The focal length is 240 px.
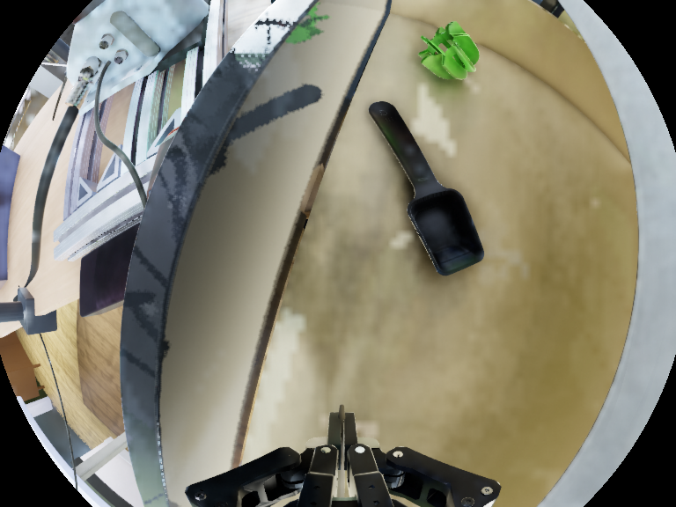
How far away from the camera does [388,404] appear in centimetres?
16.9

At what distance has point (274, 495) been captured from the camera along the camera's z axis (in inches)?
2.86

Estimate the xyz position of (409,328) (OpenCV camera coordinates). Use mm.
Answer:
(55, 57, 173)

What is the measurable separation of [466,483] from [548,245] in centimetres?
22.0

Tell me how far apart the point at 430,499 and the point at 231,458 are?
17.3cm

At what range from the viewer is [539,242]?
0.578ft

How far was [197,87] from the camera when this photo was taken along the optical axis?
0.16 m

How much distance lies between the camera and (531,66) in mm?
181

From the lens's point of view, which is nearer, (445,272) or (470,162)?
(445,272)

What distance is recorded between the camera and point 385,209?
0.18 m

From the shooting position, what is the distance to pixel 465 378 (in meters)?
0.17

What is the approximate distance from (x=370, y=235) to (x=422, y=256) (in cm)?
4.3

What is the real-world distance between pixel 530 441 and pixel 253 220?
359 mm

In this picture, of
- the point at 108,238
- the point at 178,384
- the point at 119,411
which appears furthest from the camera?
the point at 119,411

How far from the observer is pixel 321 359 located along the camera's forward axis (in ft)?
0.57

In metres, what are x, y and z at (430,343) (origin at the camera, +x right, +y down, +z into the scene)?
(0.073, 0.071, 0.172)

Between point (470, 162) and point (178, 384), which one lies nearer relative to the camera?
point (178, 384)
